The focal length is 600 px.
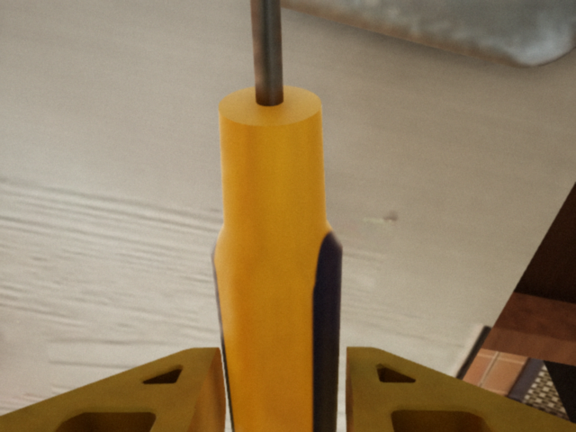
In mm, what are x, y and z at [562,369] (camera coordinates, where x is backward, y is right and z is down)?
(-344, 159, 88)

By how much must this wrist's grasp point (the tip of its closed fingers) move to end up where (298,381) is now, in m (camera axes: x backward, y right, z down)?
(0.016, 0.002, -0.002)

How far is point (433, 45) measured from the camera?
122 mm

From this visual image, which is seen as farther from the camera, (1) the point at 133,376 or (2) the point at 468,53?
(2) the point at 468,53

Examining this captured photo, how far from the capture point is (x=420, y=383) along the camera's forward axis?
76 mm

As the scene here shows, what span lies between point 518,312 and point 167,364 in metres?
0.185

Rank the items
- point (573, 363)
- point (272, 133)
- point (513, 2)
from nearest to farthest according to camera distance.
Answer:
point (272, 133), point (513, 2), point (573, 363)

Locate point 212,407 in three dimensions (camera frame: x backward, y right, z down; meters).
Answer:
(-0.084, -0.011, 0.027)

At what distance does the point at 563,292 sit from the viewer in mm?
248

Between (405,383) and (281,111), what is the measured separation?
3.9 cm

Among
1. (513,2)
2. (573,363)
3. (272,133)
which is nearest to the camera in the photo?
(272,133)

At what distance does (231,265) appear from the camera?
7.0 cm

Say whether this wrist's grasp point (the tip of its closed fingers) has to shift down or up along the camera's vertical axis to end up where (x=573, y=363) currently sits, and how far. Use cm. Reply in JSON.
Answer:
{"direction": "down", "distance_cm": 3.3}

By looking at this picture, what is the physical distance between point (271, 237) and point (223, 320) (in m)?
0.017

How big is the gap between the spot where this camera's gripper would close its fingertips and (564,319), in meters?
0.180

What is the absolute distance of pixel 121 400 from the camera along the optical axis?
73mm

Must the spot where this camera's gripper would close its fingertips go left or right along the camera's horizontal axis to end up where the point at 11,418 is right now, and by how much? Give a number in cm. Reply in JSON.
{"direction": "left", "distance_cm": 3.1}

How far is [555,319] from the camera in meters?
0.234

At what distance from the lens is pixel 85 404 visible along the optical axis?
0.072 metres

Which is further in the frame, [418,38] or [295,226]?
[418,38]

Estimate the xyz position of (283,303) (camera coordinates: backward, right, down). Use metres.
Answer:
(-0.070, 0.000, 0.010)

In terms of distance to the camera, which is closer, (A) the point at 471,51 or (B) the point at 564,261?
(A) the point at 471,51

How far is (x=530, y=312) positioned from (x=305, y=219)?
0.641ft

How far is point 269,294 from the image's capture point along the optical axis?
69mm

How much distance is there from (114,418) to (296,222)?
0.032 m

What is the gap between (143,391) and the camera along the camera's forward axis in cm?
7.5
